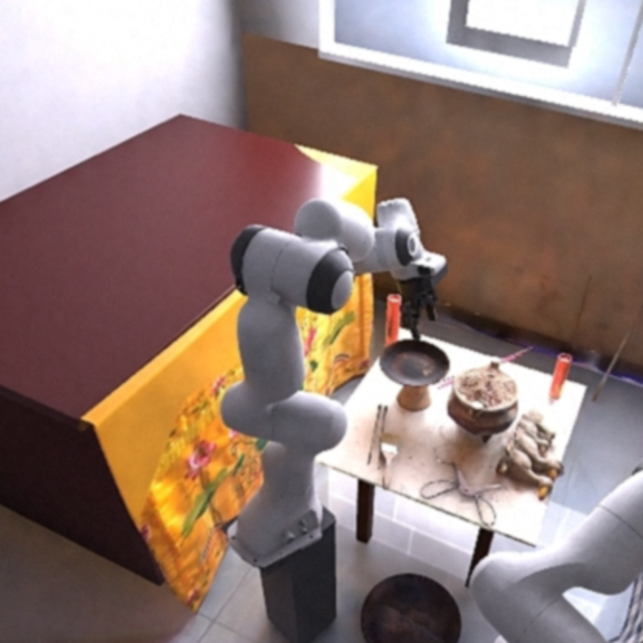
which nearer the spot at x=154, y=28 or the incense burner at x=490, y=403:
incense burner at x=490, y=403
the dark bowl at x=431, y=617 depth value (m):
1.7
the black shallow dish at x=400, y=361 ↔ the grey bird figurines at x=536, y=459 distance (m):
0.4
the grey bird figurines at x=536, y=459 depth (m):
1.5
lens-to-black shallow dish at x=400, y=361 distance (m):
1.7
